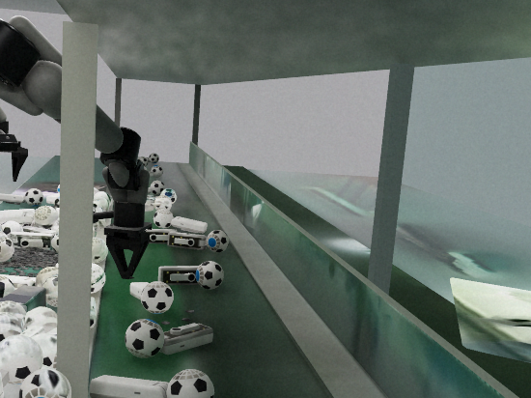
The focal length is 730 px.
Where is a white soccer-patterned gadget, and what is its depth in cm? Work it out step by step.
Pixel: (186, 395)
Edges: (90, 393), (214, 393)
Span in pixels = 214 − 90 = 124 px
Real span ≈ 17.7 cm
Depth = focal length × real span / span in pixels = 730 × 17.7 / 124 = 104.2 cm
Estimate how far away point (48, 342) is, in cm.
106.2
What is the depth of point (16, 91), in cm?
104.4
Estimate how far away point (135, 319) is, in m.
1.39
